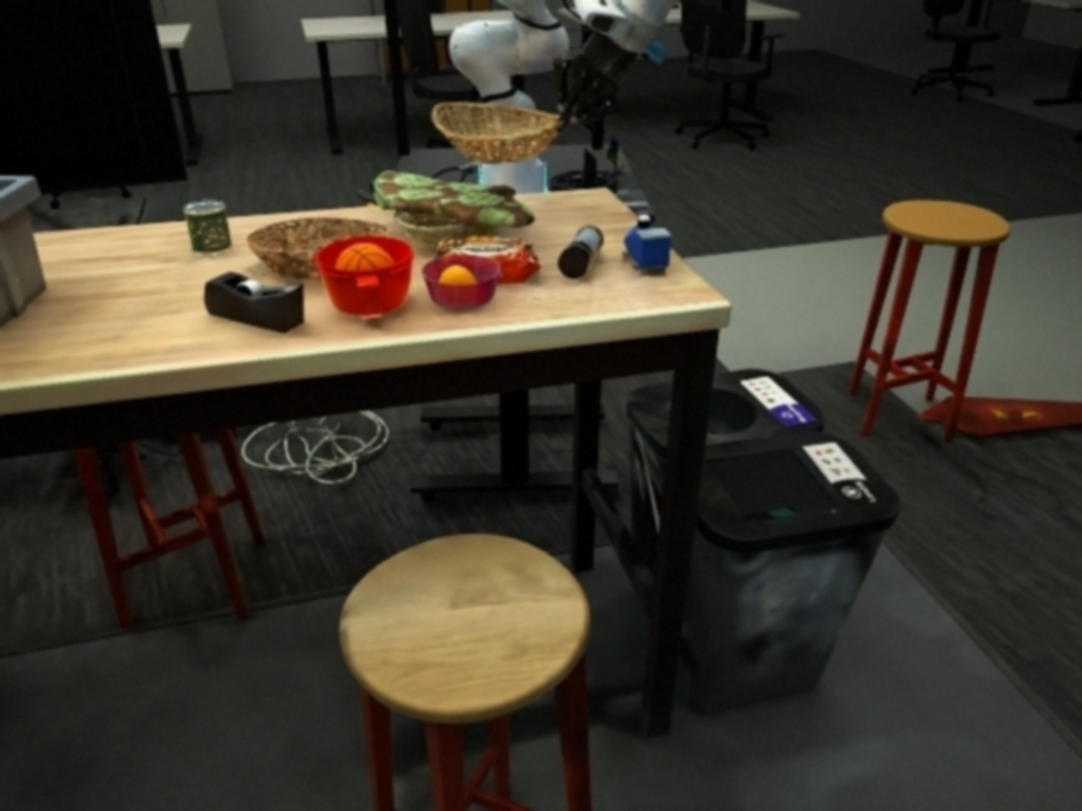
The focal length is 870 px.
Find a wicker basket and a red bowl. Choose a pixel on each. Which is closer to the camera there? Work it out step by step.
Wicker basket: pixel (479, 137), depth ≈ 137.6 cm
Red bowl: pixel (384, 288), depth ≈ 124.2 cm
Depths: 124.2 < 137.6
Closer to the camera: red bowl
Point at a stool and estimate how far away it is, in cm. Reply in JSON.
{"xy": [100, 512], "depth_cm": 193.8}
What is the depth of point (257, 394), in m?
1.21
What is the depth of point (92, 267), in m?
1.43
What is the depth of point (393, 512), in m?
2.48
